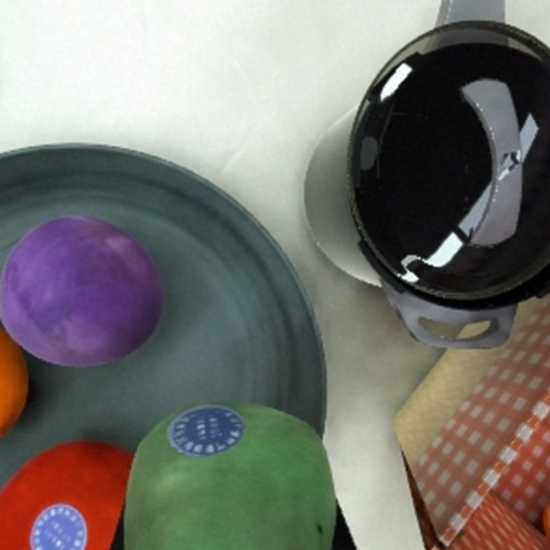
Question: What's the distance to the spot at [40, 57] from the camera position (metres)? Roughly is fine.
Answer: Around 0.22 metres

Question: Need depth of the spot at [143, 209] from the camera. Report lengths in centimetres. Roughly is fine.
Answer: Around 23 centimetres

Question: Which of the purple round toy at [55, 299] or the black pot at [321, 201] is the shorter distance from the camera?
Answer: The purple round toy

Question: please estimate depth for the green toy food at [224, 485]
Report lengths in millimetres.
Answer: Around 105 millimetres

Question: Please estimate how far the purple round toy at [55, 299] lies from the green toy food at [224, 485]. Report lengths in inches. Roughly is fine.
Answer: Around 4 inches

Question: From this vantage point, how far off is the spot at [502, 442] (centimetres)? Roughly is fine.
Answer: Around 19 centimetres

